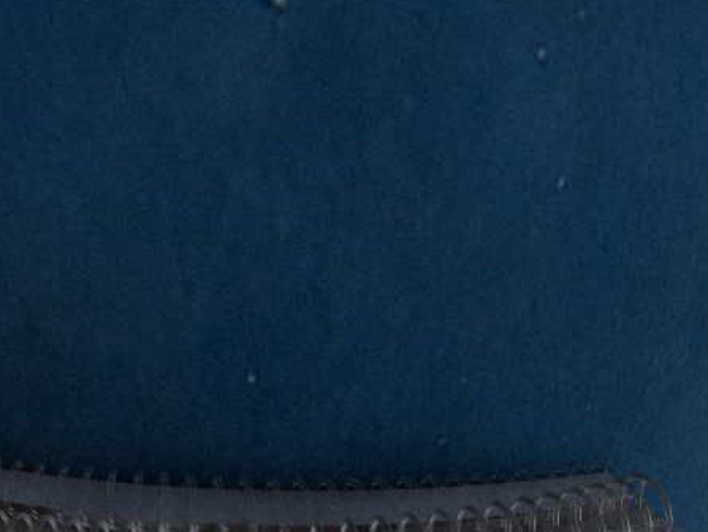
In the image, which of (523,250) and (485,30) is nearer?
(485,30)

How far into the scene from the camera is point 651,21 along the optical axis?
15.9cm

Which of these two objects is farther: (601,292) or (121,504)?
(601,292)

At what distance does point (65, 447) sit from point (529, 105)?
0.21 m

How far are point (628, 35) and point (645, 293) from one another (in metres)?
0.10

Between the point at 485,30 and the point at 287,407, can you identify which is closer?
the point at 485,30

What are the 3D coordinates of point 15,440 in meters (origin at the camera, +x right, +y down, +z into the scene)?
(-0.133, 0.069, 0.168)

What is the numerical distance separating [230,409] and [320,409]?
32 millimetres

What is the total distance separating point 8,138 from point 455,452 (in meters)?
0.20

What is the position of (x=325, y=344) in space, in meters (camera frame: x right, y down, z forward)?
(-0.010, 0.026, 0.175)

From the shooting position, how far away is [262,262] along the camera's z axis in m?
0.16

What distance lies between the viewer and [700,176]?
0.589ft

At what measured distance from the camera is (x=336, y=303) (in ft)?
0.56

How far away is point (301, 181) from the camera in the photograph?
0.16m

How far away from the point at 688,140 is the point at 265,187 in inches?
6.41

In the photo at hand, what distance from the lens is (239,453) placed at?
0.18 m

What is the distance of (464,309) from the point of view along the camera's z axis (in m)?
0.18

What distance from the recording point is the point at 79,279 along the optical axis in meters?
0.15

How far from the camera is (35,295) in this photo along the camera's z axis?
15.4 centimetres

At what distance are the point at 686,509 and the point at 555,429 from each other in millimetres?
136

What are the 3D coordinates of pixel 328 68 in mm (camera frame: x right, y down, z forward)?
(-7, -59, 150)
